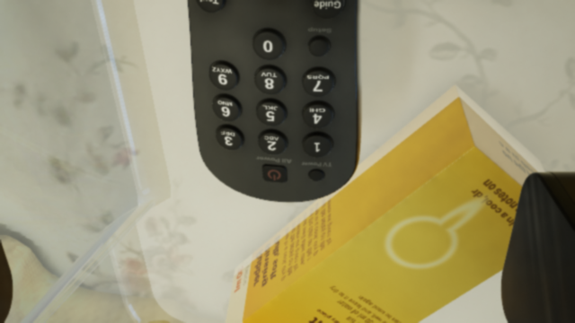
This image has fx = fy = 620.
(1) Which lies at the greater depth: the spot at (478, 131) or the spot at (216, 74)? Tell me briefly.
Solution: the spot at (478, 131)
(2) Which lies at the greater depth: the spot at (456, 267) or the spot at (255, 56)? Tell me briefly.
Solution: the spot at (456, 267)
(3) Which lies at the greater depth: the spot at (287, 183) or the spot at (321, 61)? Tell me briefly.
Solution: the spot at (287, 183)
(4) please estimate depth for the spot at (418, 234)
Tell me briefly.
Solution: About 209 millimeters from the camera.
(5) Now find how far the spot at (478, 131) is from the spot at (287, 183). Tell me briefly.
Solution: ~64 millimeters
